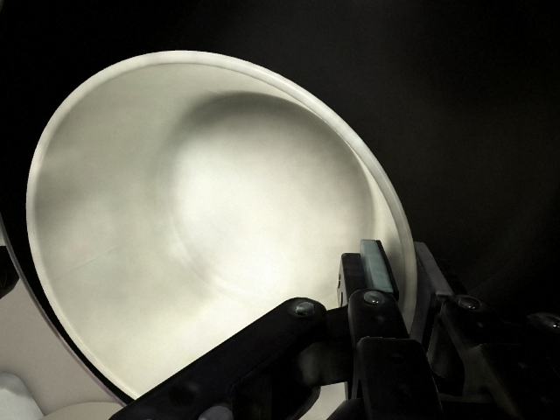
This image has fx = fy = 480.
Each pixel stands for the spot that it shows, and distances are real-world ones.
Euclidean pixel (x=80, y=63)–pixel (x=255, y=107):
86 mm.
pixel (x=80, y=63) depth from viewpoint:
217 mm.
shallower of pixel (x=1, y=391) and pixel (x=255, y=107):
Pixel (x=255, y=107).
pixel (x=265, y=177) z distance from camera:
203 mm.
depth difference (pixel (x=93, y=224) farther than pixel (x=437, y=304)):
62 mm.
